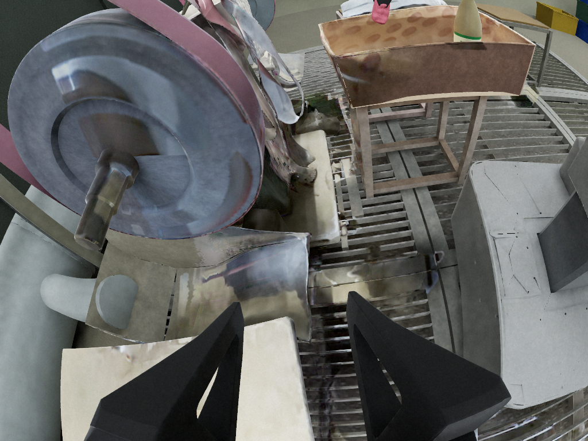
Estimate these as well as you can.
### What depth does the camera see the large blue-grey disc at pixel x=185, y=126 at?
0.193 m.

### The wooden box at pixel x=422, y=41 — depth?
0.531 m.

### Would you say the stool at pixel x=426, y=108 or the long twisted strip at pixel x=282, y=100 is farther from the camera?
The stool.

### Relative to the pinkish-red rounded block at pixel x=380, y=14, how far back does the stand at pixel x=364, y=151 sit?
0.313 m.

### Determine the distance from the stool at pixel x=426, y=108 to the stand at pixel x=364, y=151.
0.519 m.

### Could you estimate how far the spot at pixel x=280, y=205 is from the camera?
0.729 m.

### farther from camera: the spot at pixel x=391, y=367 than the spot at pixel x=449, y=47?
Nope.

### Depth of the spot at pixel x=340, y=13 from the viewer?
0.772 m.

